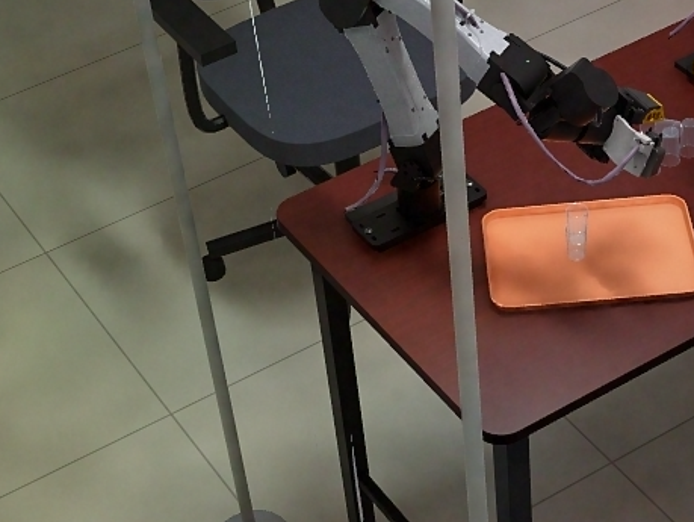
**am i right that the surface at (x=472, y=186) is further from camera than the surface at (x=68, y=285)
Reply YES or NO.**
NO

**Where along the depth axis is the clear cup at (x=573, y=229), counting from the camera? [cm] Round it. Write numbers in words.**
Two hundred forty-three centimetres

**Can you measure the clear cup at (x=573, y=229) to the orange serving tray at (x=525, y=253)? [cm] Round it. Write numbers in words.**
Eight centimetres

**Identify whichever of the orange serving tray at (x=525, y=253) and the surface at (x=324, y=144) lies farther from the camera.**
The surface at (x=324, y=144)

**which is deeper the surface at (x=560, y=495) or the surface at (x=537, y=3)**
The surface at (x=537, y=3)

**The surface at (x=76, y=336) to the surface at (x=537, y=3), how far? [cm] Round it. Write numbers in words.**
One hundred fifty centimetres

